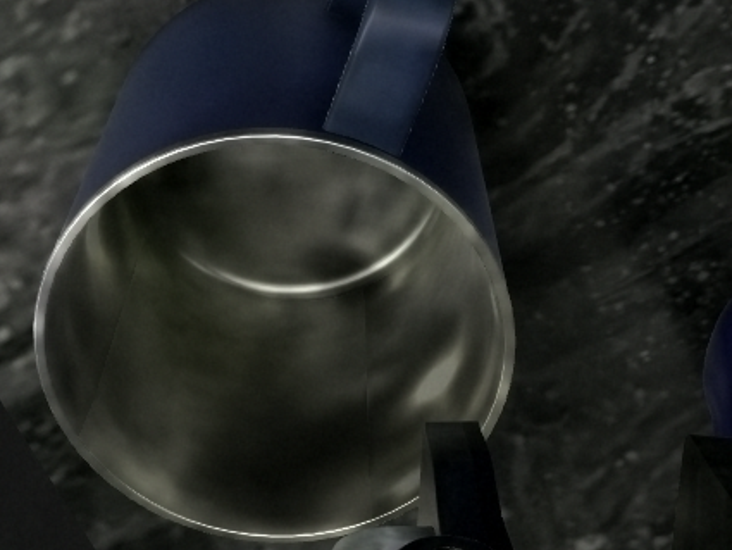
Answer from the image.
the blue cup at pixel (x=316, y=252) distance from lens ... 325 mm.
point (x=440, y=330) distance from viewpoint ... 284 mm.
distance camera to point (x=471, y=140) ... 272 mm.
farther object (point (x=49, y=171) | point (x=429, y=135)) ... Point (x=49, y=171).
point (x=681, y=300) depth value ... 341 mm.
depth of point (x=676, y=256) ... 334 mm.
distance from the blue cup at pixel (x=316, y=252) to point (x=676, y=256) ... 93 mm.
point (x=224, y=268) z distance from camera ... 326 mm.
